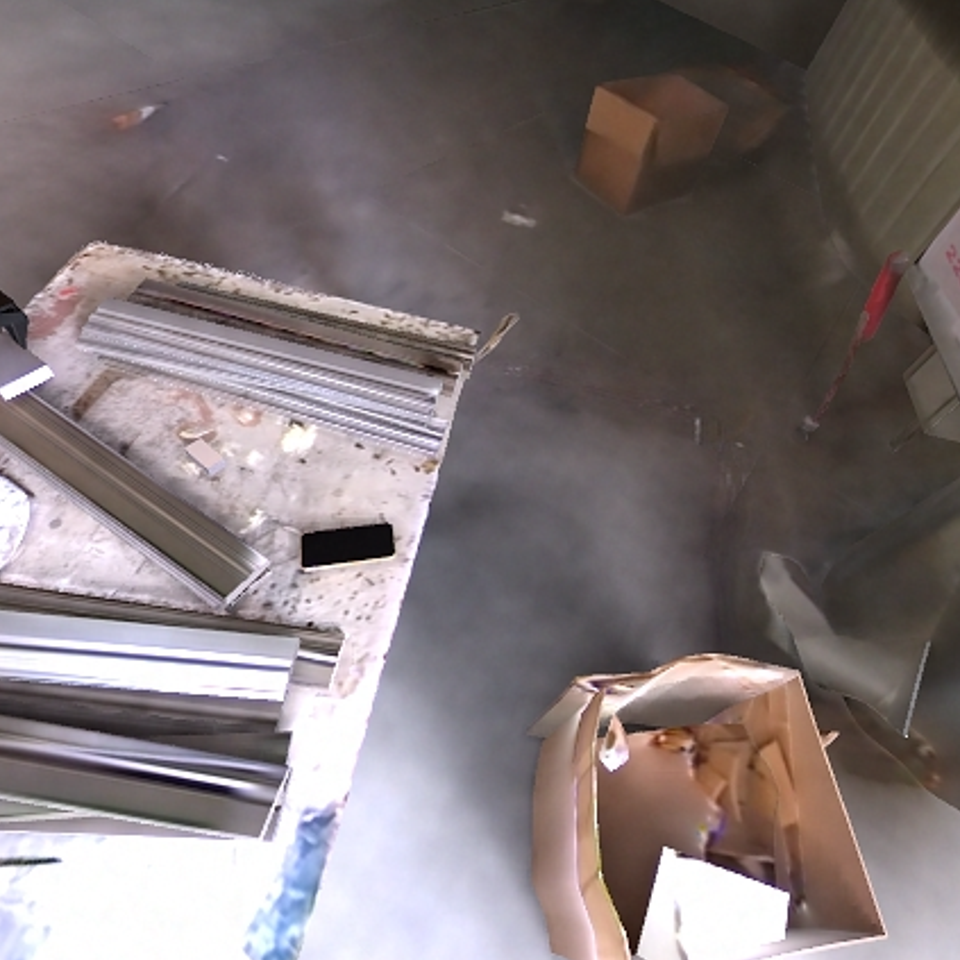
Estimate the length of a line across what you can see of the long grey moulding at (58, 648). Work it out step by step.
Real span ≈ 8.1 cm
Opposite edges: (56, 683), (61, 615)
Span in pixels = √((61 − 56)² + (683 − 615)²) = 68 px
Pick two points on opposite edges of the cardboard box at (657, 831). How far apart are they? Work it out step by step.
Real span ≈ 68.2 cm
Opposite edges: (531, 856), (841, 796)
Span in pixels = √((841 − 531)² + (856 − 796)²) = 316 px
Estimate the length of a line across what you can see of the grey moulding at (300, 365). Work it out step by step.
Real span ≈ 60.5 cm
Opposite edges: (90, 313), (437, 399)
Span in pixels = √((437 − 90)² + (399 − 313)²) = 357 px
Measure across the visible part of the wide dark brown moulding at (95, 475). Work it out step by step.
Real span ≈ 8.0 cm
Opposite edges: (81, 496), (114, 451)
Span in pixels = √((114 − 81)² + (496 − 451)²) = 56 px
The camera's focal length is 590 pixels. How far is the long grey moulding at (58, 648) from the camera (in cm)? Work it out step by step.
Distance = focal length × real span ÷ span in pixels = 590 × 8.1 ÷ 68 = 70.3 cm
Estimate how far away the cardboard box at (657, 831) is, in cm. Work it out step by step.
Distance = focal length × real span ÷ span in pixels = 590 × 68.2 ÷ 316 = 127.3 cm
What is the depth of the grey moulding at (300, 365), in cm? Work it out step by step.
Distance = focal length × real span ÷ span in pixels = 590 × 60.5 ÷ 357 = 100.0 cm
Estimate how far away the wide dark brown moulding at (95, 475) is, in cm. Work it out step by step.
Distance = focal length × real span ÷ span in pixels = 590 × 8.0 ÷ 56 = 84.3 cm
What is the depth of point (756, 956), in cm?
92.9
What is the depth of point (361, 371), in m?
1.049
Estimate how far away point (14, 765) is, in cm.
62.6
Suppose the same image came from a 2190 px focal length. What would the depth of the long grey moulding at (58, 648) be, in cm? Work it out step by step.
Distance = focal length × real span ÷ span in pixels = 2190 × 8.1 ÷ 68 = 260.9 cm
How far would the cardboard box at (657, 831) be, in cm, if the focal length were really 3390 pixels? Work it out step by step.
Distance = focal length × real span ÷ span in pixels = 3390 × 68.2 ÷ 316 = 731.6 cm
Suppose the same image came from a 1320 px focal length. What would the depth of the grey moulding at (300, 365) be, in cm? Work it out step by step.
Distance = focal length × real span ÷ span in pixels = 1320 × 60.5 ÷ 357 = 223.7 cm
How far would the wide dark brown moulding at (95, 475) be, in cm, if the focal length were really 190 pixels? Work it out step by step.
Distance = focal length × real span ÷ span in pixels = 190 × 8.0 ÷ 56 = 27.1 cm
